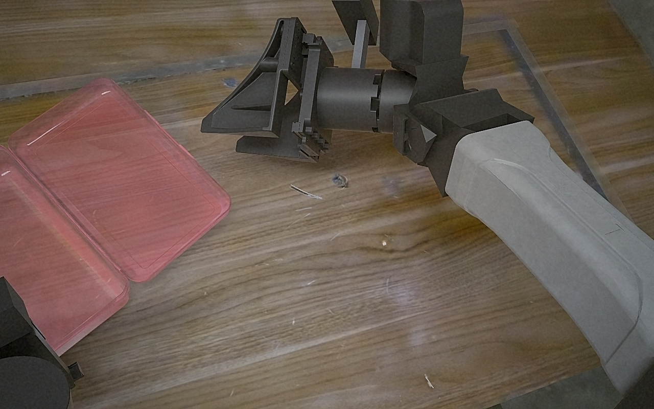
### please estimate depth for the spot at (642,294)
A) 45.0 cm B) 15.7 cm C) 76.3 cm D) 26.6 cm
D

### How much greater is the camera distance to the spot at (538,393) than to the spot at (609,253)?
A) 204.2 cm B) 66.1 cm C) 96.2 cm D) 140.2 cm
C

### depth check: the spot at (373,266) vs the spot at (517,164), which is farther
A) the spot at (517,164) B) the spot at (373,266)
B

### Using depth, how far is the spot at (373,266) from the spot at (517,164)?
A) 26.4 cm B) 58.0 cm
A

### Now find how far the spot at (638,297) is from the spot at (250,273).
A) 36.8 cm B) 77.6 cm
A

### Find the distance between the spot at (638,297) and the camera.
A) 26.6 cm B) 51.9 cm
A

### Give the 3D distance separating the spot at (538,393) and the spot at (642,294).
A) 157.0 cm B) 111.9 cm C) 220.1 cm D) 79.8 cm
B

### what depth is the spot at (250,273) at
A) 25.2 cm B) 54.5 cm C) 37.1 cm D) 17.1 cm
B

